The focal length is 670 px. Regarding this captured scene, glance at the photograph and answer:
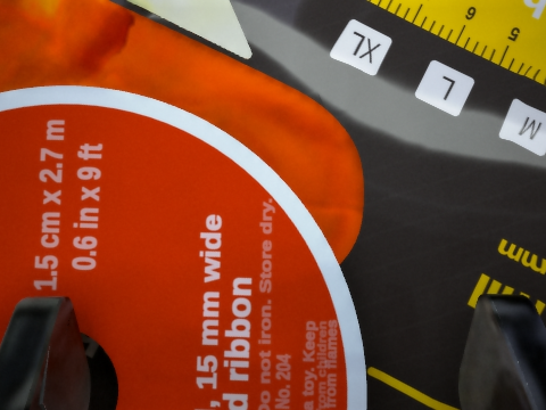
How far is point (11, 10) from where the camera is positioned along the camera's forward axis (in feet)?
0.466

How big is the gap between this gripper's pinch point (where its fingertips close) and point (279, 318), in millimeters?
5

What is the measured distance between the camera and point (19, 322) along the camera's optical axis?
88 mm

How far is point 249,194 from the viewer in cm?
11.1

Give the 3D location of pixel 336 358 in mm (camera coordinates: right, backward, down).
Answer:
(10, -108, 25)

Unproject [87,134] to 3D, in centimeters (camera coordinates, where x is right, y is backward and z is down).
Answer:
(-3.1, -11.1, -1.2)

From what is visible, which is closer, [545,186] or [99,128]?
[99,128]

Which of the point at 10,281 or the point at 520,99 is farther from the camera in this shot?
the point at 520,99

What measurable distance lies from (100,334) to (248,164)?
0.120 ft

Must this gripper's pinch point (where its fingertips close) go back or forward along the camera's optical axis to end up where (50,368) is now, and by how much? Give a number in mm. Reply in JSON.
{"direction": "back", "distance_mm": 18}

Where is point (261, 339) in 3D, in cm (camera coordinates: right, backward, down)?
(-0.2, -10.8, 2.2)

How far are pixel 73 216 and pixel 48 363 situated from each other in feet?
0.102

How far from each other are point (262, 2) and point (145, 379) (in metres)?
0.079

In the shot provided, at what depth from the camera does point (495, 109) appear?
139mm

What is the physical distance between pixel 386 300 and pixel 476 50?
0.055m

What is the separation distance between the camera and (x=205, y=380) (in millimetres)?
108

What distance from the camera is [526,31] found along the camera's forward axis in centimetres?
14.1

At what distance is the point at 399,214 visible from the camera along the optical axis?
0.136 m

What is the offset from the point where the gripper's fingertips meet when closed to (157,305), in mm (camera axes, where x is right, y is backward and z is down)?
(-19, -5, -2)

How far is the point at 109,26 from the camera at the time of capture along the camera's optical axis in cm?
13.9

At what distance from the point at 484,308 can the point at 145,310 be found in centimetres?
5.2

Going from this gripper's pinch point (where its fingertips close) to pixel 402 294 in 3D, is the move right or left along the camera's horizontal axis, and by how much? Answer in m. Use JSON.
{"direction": "right", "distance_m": 0.025}

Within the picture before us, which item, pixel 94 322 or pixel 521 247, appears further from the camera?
pixel 521 247

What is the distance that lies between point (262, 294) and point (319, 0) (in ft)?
0.215

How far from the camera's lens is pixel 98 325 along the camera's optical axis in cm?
10.8
